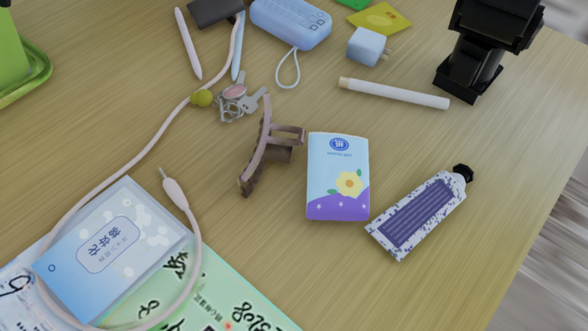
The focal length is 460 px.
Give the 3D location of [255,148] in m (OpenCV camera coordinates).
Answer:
(-0.041, -0.018, 0.488)

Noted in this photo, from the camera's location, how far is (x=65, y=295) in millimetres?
403

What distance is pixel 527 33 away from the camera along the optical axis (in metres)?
0.474

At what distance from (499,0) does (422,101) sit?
14.6cm

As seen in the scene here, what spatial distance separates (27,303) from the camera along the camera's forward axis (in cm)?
41.1

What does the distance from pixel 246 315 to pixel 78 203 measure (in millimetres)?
207

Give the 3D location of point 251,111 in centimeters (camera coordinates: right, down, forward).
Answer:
(-5.2, -6.5, 55.3)

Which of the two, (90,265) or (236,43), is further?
(236,43)

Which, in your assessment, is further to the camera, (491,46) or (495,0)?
(491,46)

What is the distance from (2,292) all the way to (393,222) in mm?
372

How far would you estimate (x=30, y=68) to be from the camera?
57.5 cm

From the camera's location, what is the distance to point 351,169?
47.2 centimetres

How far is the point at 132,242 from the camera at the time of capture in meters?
0.433

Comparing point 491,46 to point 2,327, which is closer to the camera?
point 2,327

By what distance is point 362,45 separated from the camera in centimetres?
59.8

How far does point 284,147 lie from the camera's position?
500 mm

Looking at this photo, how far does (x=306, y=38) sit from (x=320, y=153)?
197mm
